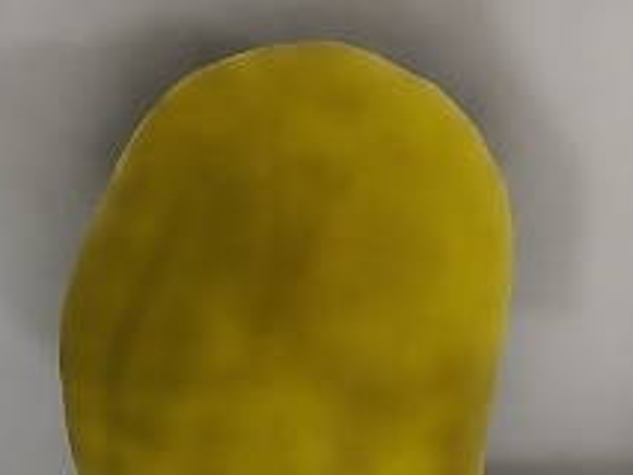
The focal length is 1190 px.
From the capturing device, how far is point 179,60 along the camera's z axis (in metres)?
0.142

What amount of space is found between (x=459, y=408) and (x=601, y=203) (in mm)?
43

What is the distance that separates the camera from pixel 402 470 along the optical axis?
0.110 metres

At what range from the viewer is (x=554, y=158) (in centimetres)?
14.3

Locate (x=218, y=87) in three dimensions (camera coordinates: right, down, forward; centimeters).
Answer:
(-0.9, -1.4, 11.2)

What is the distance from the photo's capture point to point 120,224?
0.374 feet

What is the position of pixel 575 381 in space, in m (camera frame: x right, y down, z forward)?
(0.033, 0.018, 0.155)

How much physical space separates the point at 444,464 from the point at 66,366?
0.133 ft

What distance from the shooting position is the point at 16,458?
0.550ft

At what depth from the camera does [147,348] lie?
111mm

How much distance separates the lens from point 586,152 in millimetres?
143

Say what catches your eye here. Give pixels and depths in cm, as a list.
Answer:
- yellow lemon (215,366): 10.7 cm

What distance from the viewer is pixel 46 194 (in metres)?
0.151
